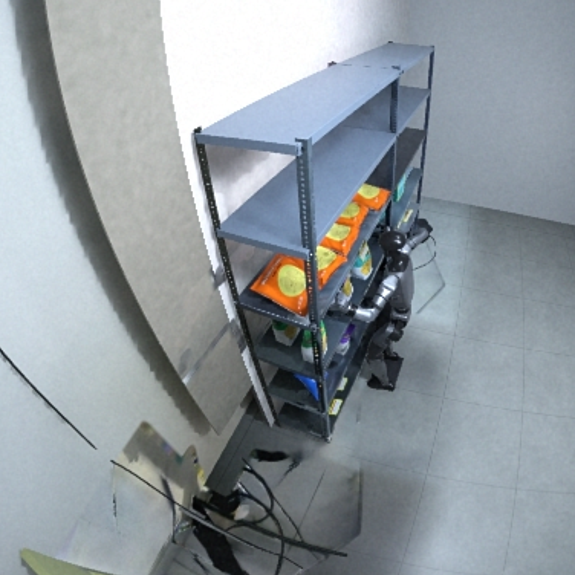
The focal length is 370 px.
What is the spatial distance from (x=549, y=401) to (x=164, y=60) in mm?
3014

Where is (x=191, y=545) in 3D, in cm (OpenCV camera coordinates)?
(-65.0, 158.5, 190.4)

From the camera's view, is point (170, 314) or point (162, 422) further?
point (162, 422)

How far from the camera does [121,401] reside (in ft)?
4.706

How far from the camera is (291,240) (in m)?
1.254

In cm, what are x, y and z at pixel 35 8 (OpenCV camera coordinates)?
(-73.2, -68.3, 65.2)

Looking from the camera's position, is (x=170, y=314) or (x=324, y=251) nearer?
(x=170, y=314)

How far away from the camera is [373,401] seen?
250.7 cm

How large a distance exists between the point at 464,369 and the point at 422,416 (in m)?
0.525

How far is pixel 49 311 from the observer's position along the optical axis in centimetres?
104.7

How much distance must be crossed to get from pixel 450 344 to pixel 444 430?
2.482ft

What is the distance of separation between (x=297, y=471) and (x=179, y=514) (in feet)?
2.616

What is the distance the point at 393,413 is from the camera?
7.914 ft

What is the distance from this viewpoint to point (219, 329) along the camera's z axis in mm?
1626

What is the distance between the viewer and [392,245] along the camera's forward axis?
1771 mm

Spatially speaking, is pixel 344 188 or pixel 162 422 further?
pixel 162 422

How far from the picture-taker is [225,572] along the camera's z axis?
5.806ft
